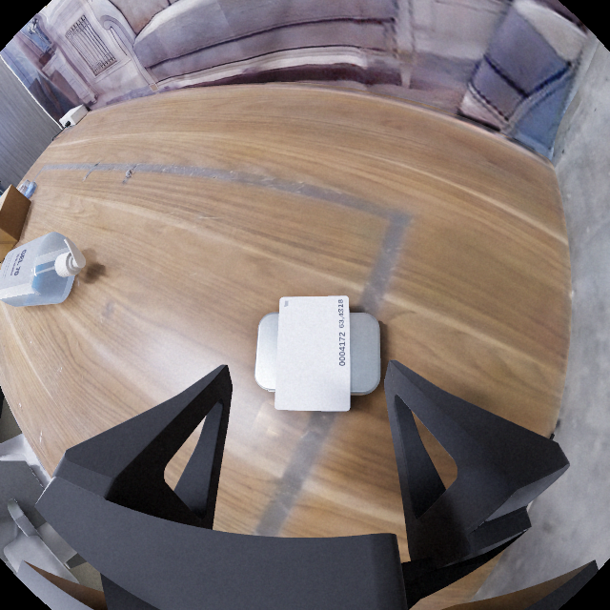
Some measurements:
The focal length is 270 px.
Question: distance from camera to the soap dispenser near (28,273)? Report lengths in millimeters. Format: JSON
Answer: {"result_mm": 221}

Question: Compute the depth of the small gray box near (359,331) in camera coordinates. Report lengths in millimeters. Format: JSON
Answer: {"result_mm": 202}

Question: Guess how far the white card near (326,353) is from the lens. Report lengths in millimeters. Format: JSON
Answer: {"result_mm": 197}

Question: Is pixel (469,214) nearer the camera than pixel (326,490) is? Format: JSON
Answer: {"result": false}

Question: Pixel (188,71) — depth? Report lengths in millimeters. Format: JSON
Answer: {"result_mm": 399}

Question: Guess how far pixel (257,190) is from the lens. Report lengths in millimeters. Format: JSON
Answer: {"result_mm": 294}

